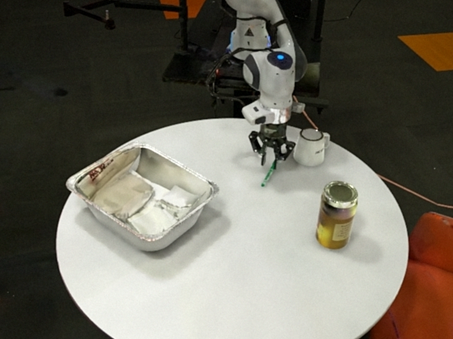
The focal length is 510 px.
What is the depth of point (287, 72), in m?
1.29
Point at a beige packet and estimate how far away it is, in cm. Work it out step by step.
Pixel: (110, 191)
Opposite edges: (104, 161), (140, 208)
Apparent size = √((140 - 104)² + (208 - 161)²) = 59 px
Physical size ≈ 16.1 cm
Depth = focal length · physical size / apparent size = 510 · 16.1 / 59 = 139.2 cm
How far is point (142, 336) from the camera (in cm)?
104.9
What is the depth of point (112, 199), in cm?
132.2
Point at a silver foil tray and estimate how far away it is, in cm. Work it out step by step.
Pixel: (187, 178)
Opposite edges: (111, 230), (166, 154)
Apparent size = √((166 - 111)² + (230 - 154)²) = 94 px
Physical size ≈ 24.9 cm
Depth = focal length · physical size / apparent size = 510 · 24.9 / 94 = 135.1 cm
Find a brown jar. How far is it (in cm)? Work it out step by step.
Pixel: (341, 226)
Opposite edges: (317, 220), (351, 226)
Apparent size = √((351 - 317)² + (226 - 220)²) = 35 px
Physical size ≈ 8.5 cm
Depth = focal length · physical size / apparent size = 510 · 8.5 / 35 = 123.9 cm
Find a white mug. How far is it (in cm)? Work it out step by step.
Pixel: (305, 156)
Opposite edges: (307, 166), (316, 128)
Apparent size = √((316 - 307)² + (166 - 128)²) = 39 px
Physical size ≈ 11.8 cm
Depth = focal length · physical size / apparent size = 510 · 11.8 / 39 = 154.3 cm
